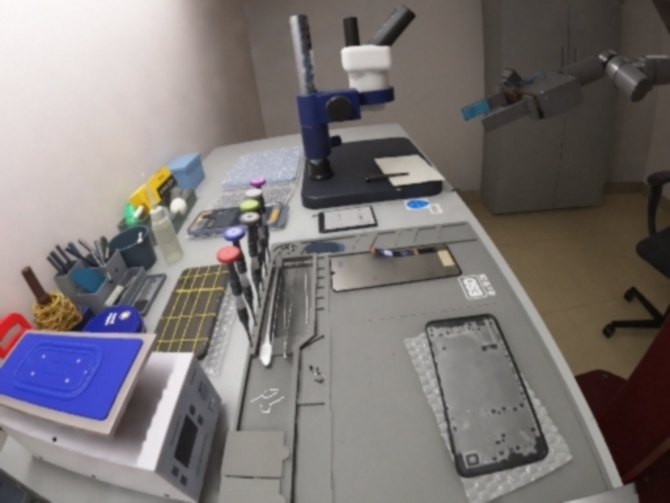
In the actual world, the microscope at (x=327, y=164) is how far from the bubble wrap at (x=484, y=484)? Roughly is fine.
approx. 57 centimetres
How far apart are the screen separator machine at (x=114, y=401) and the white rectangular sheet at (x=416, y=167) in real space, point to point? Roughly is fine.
approx. 61 centimetres
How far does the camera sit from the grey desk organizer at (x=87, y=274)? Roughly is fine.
approx. 39 centimetres
